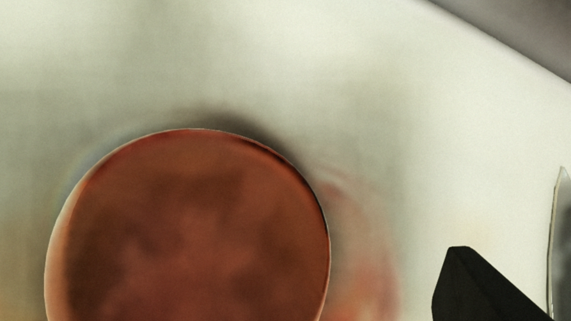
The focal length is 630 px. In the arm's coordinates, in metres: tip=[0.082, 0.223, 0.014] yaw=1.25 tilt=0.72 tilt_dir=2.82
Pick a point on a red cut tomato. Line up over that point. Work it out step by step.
Red cut tomato: at (225, 297)
Going straight down, the gripper lands at: (200, 245)
Offset right in the picture ≈ 0.005 m
Offset up in the picture ≈ -0.011 m
Picture right, in the arm's axes = (cos(yaw), sin(yaw)) = (cos(1.25), sin(1.25)) = (0.315, 0.949)
Picture up, in the arm's axes = (-sin(yaw), cos(yaw)) = (-0.949, 0.315)
Move = offset right × picture right + offset up × picture up = 0.005 × (0.315, 0.949) + (-0.011) × (-0.949, 0.315) = (0.012, 0.001) m
New position = tip + move = (0.082, 0.223) + (0.012, 0.001) = (0.094, 0.224) m
Distance to move = √(0.012² + 0.001²) = 0.012 m
Lined up before moving (within 0.02 m)? 0.012 < 0.02, so yes
